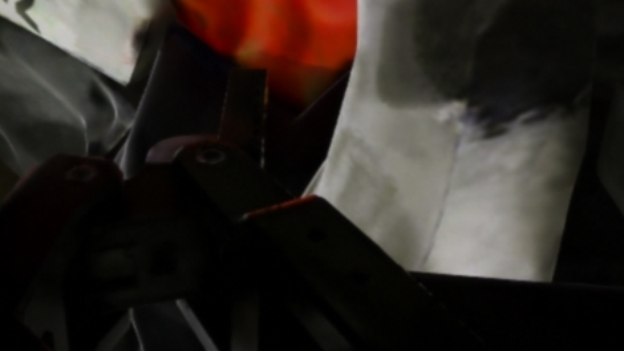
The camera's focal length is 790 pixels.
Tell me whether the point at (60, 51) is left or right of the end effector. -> left
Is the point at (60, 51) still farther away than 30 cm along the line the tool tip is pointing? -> no
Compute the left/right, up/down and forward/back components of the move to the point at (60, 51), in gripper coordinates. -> 12.2 cm left, 4.2 cm down, 13.8 cm forward
